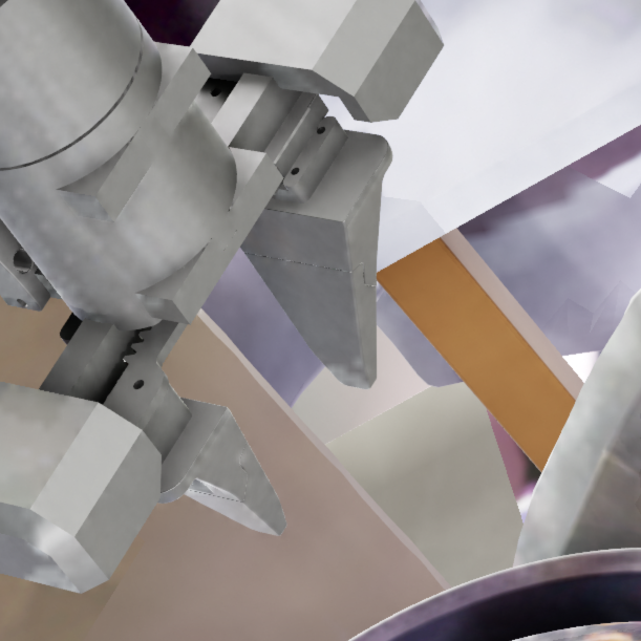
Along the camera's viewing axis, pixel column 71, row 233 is 112.3 centimetres out.
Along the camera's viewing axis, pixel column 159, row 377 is 114.0 centimetres out.
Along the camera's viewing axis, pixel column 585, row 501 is 162.4 centimetres out.
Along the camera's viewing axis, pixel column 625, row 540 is 158.4 centimetres out.
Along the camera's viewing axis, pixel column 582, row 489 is 163.3 centimetres out.
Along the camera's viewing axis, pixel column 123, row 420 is 112.5 centimetres out.
